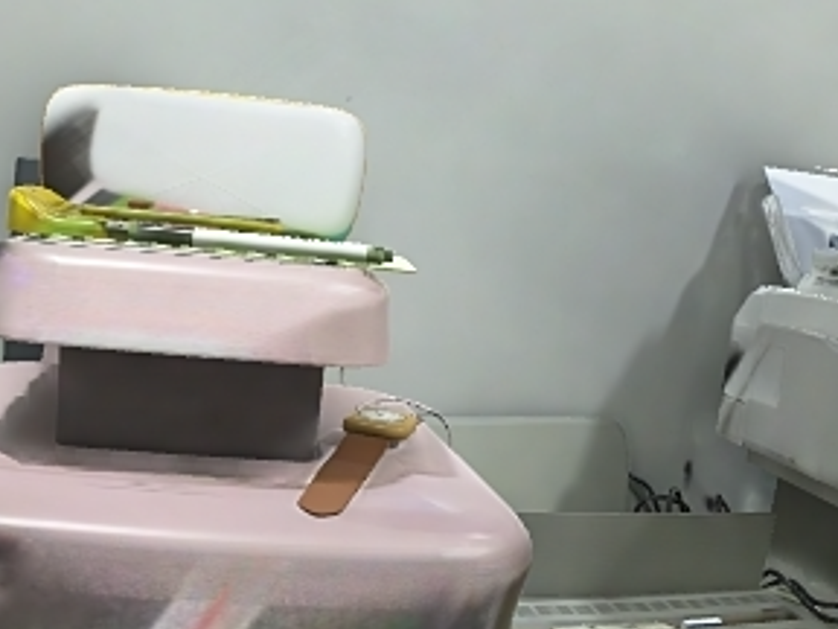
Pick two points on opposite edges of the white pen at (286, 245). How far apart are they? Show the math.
Real size ≈ 14.2 cm
Edges: (128, 231), (392, 256)
Size in the image = √((392 − 128)² + (256 − 231)²) = 265 px
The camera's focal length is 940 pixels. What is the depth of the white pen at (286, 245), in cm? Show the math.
Distance = focal length × real size ÷ size in the image = 940 × 14.2 ÷ 265 = 50.4 cm
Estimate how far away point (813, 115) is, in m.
1.004
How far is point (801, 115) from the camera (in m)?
1.002
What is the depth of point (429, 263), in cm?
96.8
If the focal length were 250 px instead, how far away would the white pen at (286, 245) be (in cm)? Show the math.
Distance = focal length × real size ÷ size in the image = 250 × 14.2 ÷ 265 = 13.4 cm
